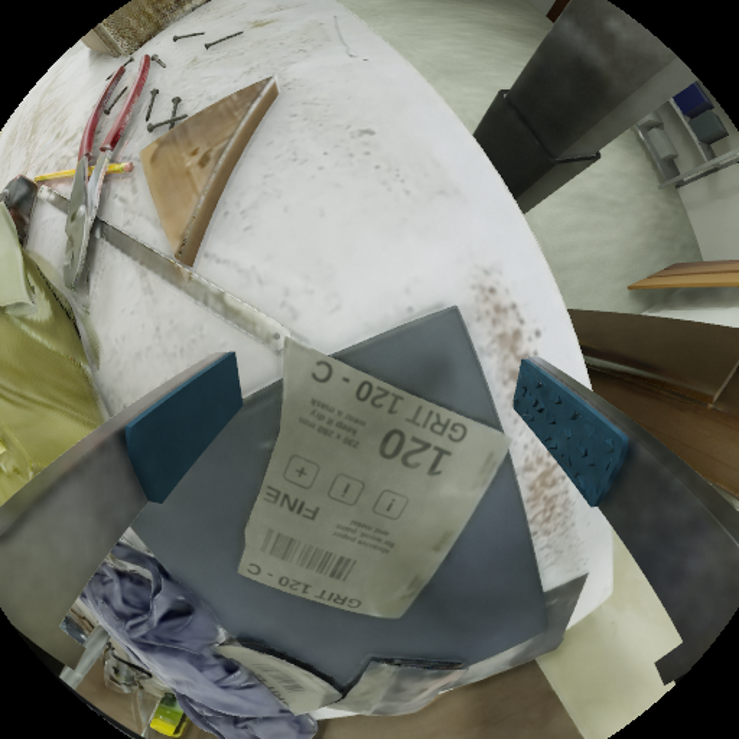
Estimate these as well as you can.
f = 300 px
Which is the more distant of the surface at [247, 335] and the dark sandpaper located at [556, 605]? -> The dark sandpaper located at [556, 605]
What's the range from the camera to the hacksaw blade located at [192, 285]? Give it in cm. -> 14.1 cm
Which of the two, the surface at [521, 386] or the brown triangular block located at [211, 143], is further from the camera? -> The brown triangular block located at [211, 143]
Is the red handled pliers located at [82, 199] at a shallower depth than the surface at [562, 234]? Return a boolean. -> True
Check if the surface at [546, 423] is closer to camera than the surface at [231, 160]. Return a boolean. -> True
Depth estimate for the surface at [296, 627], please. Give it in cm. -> 15.7 cm
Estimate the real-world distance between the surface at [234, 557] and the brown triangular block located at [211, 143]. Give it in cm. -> 24.7 cm
